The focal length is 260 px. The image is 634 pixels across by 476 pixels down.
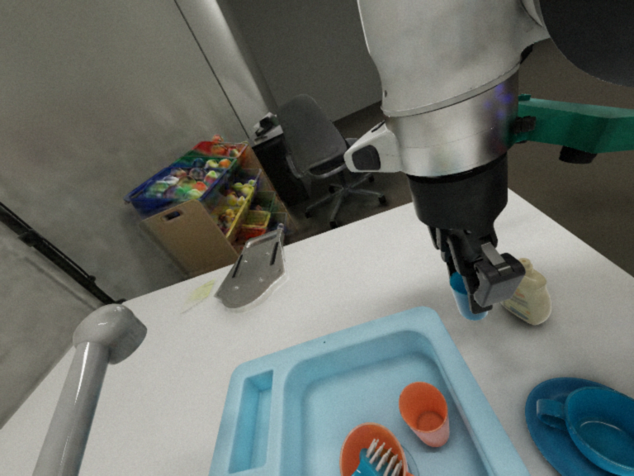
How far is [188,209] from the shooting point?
1.05 meters

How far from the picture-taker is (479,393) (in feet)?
0.71

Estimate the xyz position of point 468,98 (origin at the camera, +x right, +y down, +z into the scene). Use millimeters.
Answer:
(91, -83, 157)

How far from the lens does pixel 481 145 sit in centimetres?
17.1

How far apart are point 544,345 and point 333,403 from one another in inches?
10.21

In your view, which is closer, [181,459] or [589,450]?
[589,450]

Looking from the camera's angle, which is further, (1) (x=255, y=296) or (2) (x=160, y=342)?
(2) (x=160, y=342)

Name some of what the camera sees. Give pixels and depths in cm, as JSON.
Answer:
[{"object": "orange cup", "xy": [427, 403], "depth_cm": 26.4}, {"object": "sticky note", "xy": [188, 302], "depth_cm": 69.5}, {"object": "chair", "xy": [323, 140], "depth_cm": 177.0}, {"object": "blue utensil", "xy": [373, 468], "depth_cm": 22.5}, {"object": "grey metal plate", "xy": [248, 287], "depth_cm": 60.7}]

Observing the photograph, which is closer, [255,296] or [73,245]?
[255,296]

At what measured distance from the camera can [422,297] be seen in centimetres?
42.7

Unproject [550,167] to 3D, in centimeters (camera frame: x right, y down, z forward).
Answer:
(135.8, -41.1, 153.0)

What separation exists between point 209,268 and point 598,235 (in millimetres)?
1683

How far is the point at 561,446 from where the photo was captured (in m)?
0.24

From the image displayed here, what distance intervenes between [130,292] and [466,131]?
119.8 centimetres

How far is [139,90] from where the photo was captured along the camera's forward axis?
1.43 metres

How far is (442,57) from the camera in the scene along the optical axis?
149mm

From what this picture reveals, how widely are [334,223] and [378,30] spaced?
1.76m

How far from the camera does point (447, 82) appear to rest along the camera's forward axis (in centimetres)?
15.4
